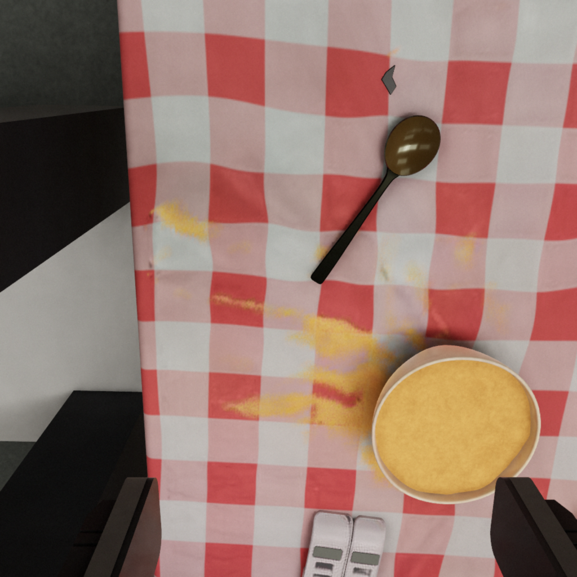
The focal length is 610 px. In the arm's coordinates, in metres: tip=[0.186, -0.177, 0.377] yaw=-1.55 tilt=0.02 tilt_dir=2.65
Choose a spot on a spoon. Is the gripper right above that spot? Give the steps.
Spoon: at (406, 148)
Where the gripper would land: (305, 229)
Error right in the image ≈ 0.069 m
Error up in the image ≈ 0.058 m
Image right, in the arm's axes = (cos(yaw), sin(yaw)) = (cos(-1.55), sin(-1.55)) = (0.021, -1.000)
Image up, in the arm's axes = (-sin(yaw), cos(yaw)) = (1.000, 0.021)
Move = error right × image right + error up × image up = 0.069 × (0.021, -1.000) + 0.058 × (1.000, 0.021) = (0.059, -0.068) m
Goal = tip + move = (0.186, -0.177) + (0.059, -0.068) = (0.245, -0.245) m
Length of the move = √(0.059² + (-0.068)²) = 0.090 m
Lined up (within 0.02 m)? 0.090 ≥ 0.02, so no
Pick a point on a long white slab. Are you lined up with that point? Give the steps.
Long white slab: at (362, 559)
Where the gripper would land: (305, 229)
Error right in the image ≈ 0.050 m
Error up in the image ≈ -0.283 m
Image right, in the arm's axes = (cos(yaw), sin(yaw)) = (cos(-1.55), sin(-1.55)) = (0.021, -1.000)
Image up, in the arm's axes = (-sin(yaw), cos(yaw)) = (1.000, 0.021)
Move = error right × image right + error up × image up = 0.050 × (0.021, -1.000) + (-0.283) × (1.000, 0.021) = (-0.282, -0.056) m
Goal = tip + move = (0.186, -0.177) + (-0.282, -0.056) = (-0.096, -0.233) m
Length of the move = √((-0.282)² + (-0.056)²) = 0.288 m
Lined up (within 0.02 m)? 0.288 ≥ 0.02, so no
